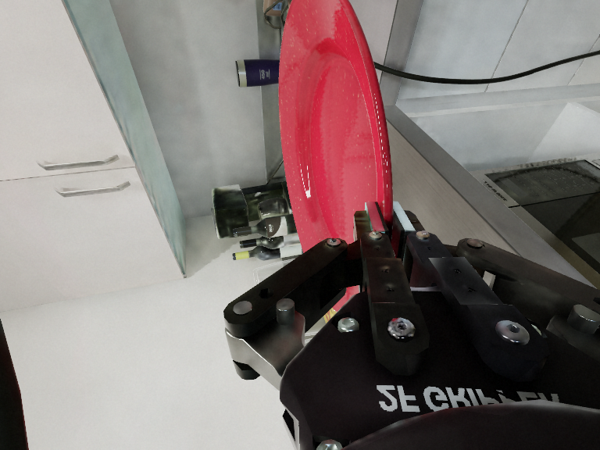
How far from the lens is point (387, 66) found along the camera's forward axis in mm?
435

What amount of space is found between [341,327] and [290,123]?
0.967ft

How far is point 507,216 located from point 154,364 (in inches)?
41.03

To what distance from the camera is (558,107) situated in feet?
1.883

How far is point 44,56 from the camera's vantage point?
57.9 cm

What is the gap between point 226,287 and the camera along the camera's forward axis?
1.150 meters

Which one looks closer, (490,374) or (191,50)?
(490,374)

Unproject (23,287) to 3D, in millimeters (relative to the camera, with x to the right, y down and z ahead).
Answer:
(-925, 207, 981)

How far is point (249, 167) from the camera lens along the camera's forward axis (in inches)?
50.63

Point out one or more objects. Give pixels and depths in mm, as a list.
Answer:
- dark blue container (260, 68): 915 mm
- dark wine bottle (287, 228): 1037 mm

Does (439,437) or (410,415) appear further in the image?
(410,415)

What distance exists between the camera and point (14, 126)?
2.129 ft

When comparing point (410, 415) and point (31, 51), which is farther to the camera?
point (31, 51)

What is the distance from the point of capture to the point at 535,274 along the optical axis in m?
0.099

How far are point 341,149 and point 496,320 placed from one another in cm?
18.9

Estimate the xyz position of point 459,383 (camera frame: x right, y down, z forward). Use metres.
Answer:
(0.037, 0.036, 0.068)

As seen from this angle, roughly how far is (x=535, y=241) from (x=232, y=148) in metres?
1.101

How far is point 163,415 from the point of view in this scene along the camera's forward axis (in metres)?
0.850
